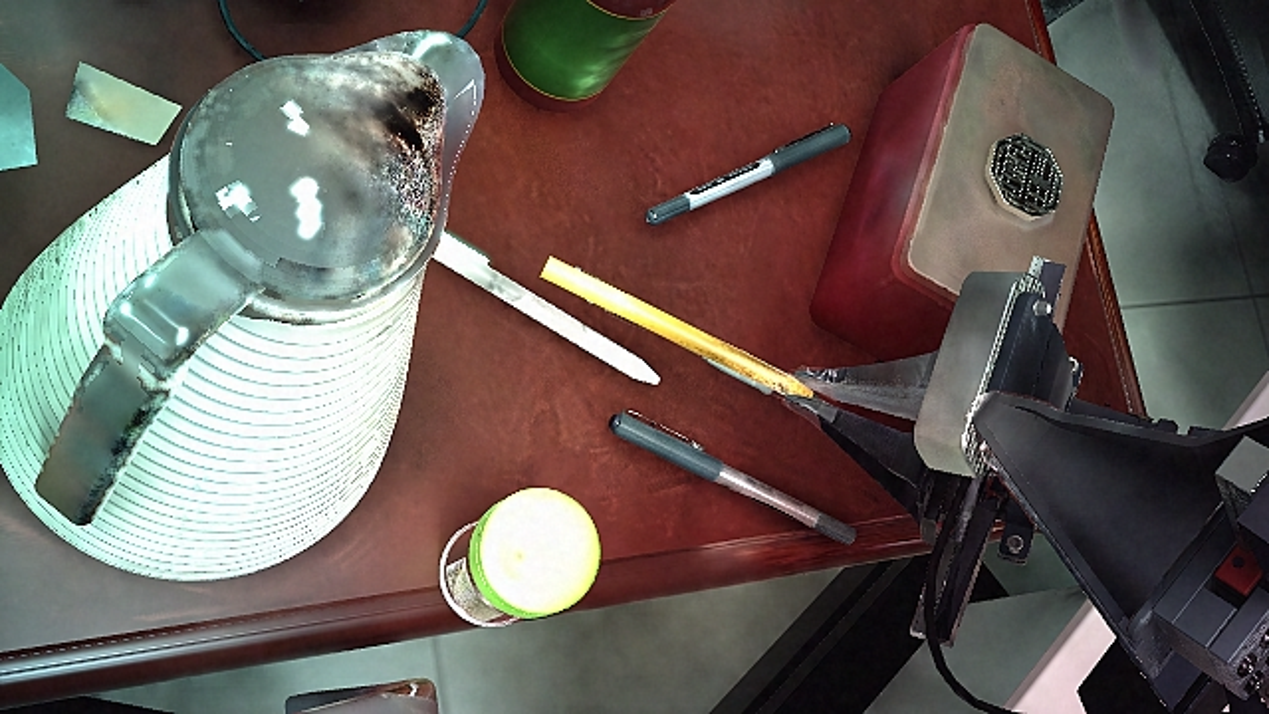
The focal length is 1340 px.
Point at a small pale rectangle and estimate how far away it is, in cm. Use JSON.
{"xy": [119, 100], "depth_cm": 58.5}
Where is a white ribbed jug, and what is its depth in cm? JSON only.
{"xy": [242, 367], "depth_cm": 38.3}
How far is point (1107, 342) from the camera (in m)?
0.77
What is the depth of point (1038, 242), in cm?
65.2
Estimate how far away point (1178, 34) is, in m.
1.89
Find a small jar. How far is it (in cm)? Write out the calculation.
Position in the image: (510, 568)
Edges: (472, 573), (596, 532)
Span in the image = √((596 - 472)² + (573 - 532)²) = 131 px
Physical span ≈ 5.2 cm
Depth = focal length · physical span / span in the image = 1340 · 5.2 / 131 = 53.2 cm
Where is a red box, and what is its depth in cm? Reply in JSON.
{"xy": [861, 276], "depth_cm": 65.0}
